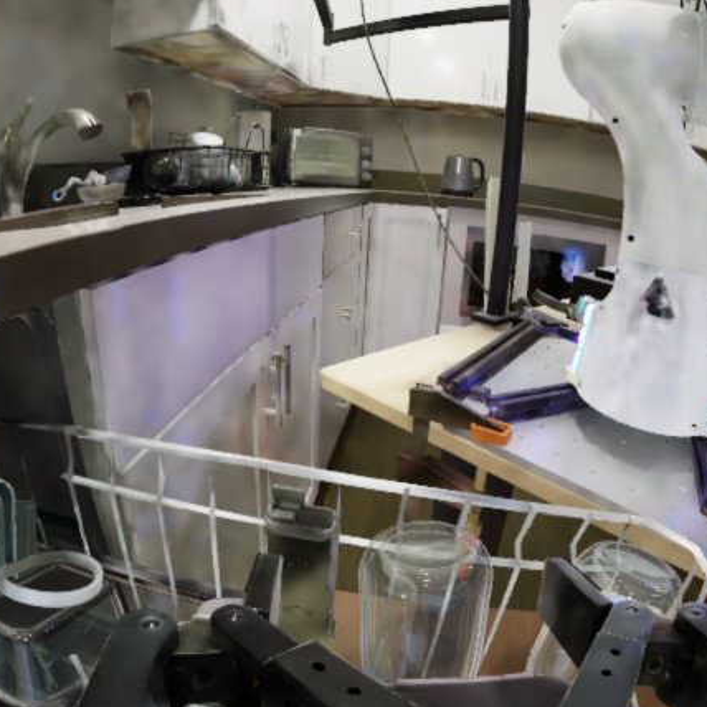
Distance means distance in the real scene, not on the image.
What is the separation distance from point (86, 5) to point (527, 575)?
1.91 metres

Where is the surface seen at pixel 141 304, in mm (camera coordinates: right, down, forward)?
(-193, -47, 430)

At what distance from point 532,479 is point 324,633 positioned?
0.22 metres

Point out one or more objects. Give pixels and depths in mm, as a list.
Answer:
- kitchen cabinet [210,413]: 597 mm
- black dish rack [161,167]: 1137 mm

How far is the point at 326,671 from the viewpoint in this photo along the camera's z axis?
0.252ft

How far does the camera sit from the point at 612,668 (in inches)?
2.94

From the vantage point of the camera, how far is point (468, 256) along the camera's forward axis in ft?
6.50

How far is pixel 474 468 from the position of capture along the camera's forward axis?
0.51m

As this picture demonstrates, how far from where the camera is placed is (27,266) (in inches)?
10.37

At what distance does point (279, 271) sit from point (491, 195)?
380 mm

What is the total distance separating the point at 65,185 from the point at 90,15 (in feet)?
1.56

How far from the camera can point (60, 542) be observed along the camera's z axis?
1.265 ft

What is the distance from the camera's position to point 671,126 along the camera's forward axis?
324mm

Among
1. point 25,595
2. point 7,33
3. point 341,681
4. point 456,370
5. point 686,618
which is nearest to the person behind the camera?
point 341,681

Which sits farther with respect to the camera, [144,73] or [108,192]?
[144,73]

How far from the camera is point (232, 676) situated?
0.10m

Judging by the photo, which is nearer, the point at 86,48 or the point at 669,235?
the point at 669,235

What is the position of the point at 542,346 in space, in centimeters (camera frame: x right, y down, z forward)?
(28.1, -1.4, 71.2)
